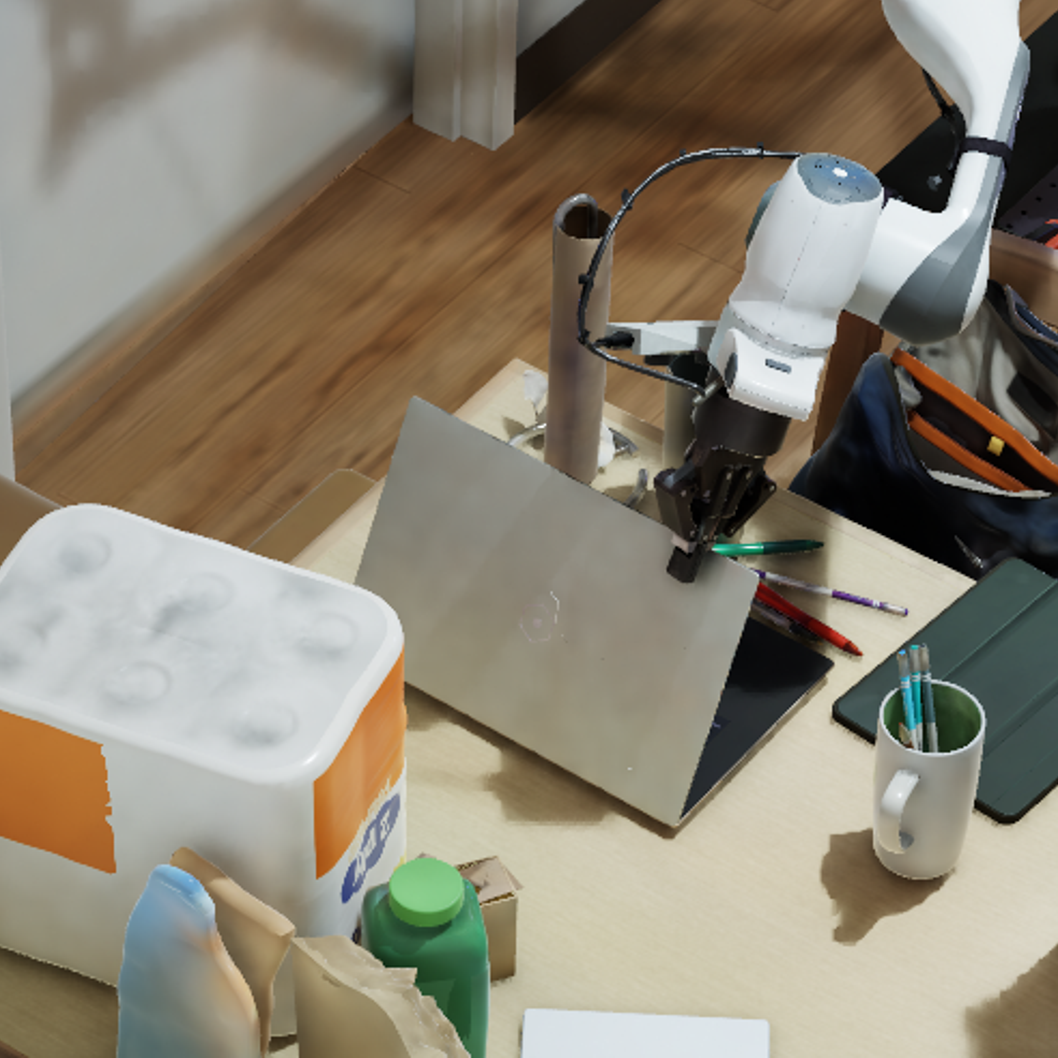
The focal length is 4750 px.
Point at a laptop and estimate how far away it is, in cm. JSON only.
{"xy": [592, 624], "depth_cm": 382.2}
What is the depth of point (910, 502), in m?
4.085
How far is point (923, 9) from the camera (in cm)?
375.9
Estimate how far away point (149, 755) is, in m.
3.472
